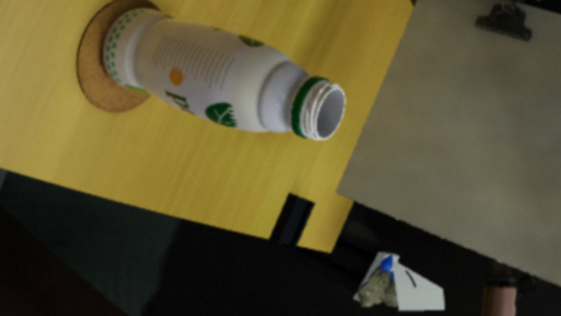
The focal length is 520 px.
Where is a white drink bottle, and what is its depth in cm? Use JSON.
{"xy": [132, 48], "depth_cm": 37.1}
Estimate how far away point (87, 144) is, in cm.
41.5
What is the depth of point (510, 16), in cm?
51.1
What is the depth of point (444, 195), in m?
0.496
